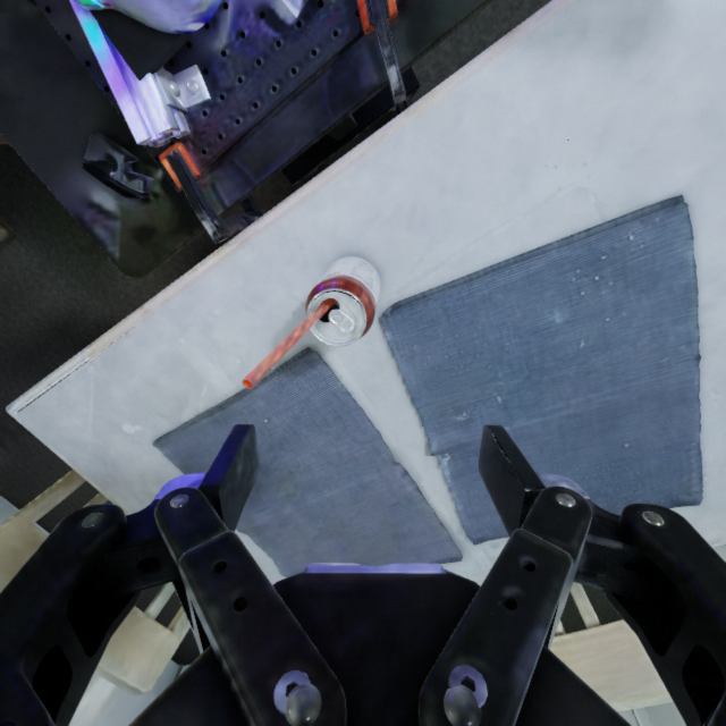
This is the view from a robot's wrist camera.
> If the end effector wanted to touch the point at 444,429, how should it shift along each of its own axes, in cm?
right: 11.1 / down: 19.1 / forward: 30.9
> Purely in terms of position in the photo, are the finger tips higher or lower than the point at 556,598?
higher
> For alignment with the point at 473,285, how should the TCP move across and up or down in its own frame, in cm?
right: 12.4 / up: 1.3
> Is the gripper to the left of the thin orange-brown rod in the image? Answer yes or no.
no
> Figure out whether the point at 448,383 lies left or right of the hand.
right
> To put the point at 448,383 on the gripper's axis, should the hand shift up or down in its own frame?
down
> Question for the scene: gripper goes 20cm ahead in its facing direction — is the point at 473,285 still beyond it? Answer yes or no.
yes
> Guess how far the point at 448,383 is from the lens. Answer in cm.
47.7
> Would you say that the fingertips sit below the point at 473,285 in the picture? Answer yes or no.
yes
